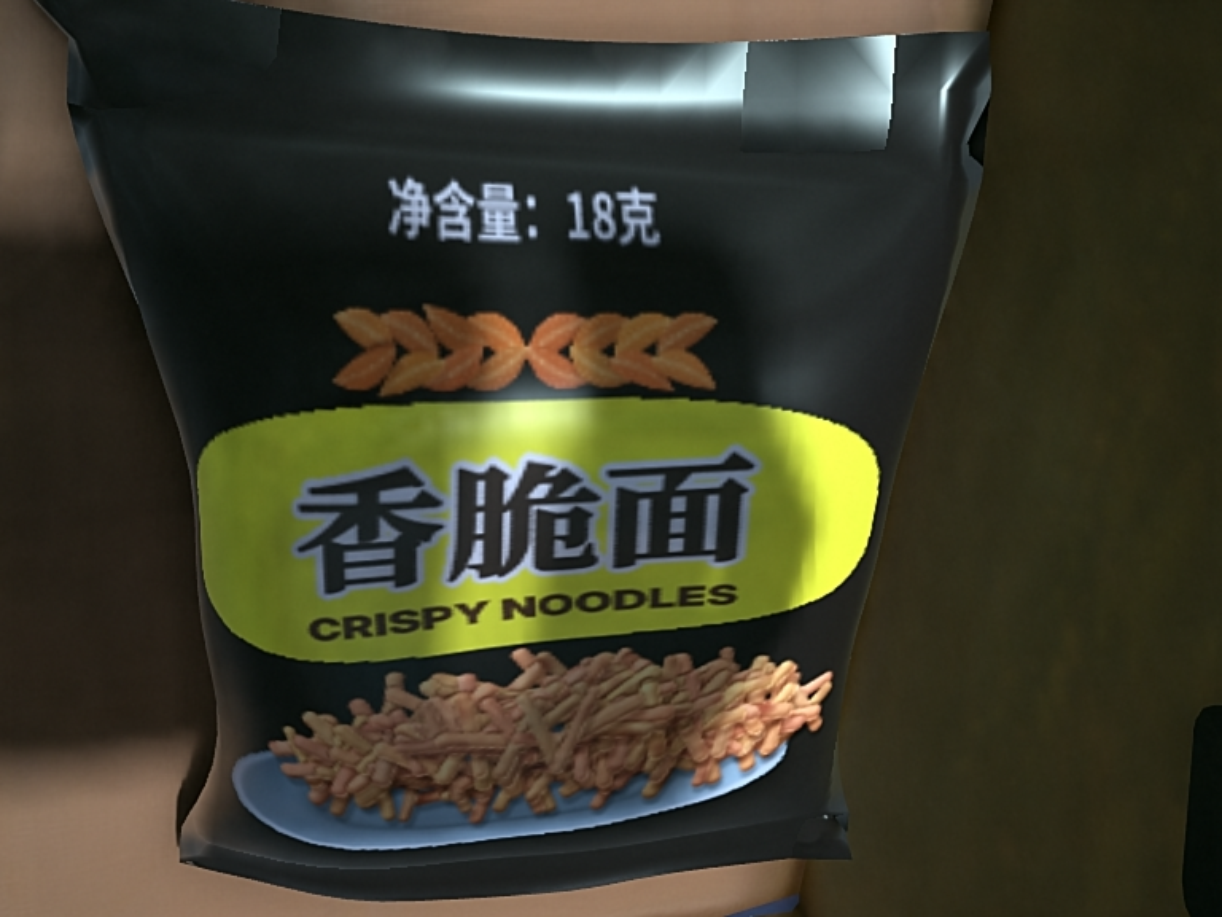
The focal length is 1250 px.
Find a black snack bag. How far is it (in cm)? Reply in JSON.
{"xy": [552, 621], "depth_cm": 12.9}
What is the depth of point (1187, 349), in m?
0.131
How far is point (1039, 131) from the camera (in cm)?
15.0
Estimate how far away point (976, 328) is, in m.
0.164
